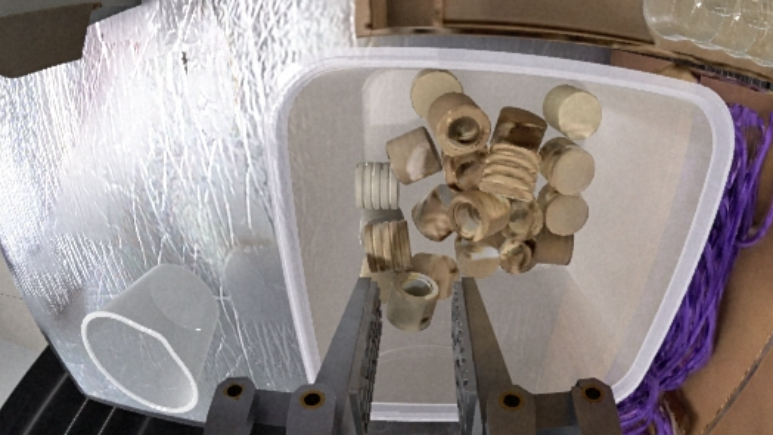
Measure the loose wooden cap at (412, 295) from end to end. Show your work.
Real size ≈ 2.4 cm
Endpoints: (405, 331), (418, 272)
Size in the image = √((418 − 405)² + (331 − 272)²) = 60 px
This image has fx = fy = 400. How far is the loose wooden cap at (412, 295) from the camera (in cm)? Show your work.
Depth = focal length × real size ÷ size in the image = 400 × 2.4 ÷ 60 = 16.0 cm
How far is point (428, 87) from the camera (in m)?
0.133
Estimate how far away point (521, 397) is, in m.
0.084
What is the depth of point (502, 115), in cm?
14.2
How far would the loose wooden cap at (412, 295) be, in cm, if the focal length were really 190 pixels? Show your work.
Depth = focal length × real size ÷ size in the image = 190 × 2.4 ÷ 60 = 7.6 cm
